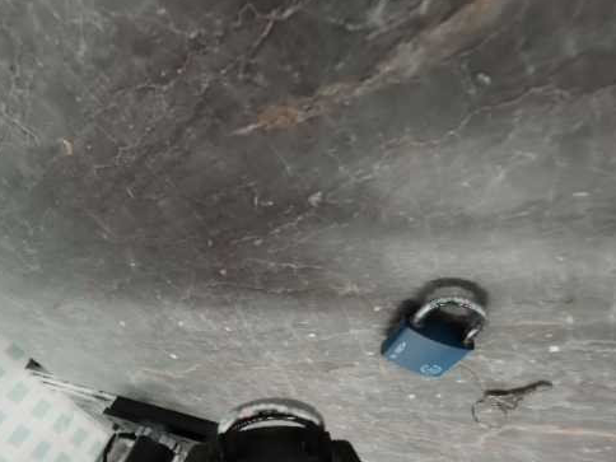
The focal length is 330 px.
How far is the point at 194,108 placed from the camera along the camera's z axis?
0.146 meters

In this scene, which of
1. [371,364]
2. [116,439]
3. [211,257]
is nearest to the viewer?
[211,257]

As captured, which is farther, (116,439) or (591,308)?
(116,439)

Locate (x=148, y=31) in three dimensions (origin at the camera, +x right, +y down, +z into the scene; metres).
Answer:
(-0.063, -0.076, 0.131)

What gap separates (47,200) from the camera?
0.213 m

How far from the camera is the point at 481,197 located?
0.140 metres

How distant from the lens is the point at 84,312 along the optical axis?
31.0 cm

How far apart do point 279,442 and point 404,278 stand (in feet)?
0.366

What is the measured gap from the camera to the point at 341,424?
307 mm

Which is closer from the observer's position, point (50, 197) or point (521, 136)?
point (521, 136)

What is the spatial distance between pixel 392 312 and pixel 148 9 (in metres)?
0.181

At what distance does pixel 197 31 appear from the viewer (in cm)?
12.7

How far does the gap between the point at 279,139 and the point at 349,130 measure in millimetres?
30

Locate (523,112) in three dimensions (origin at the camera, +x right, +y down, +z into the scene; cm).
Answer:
(6.9, -3.7, 11.9)

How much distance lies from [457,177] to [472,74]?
0.119ft

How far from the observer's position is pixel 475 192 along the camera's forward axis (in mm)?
139

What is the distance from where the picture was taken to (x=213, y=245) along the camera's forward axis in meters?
0.197
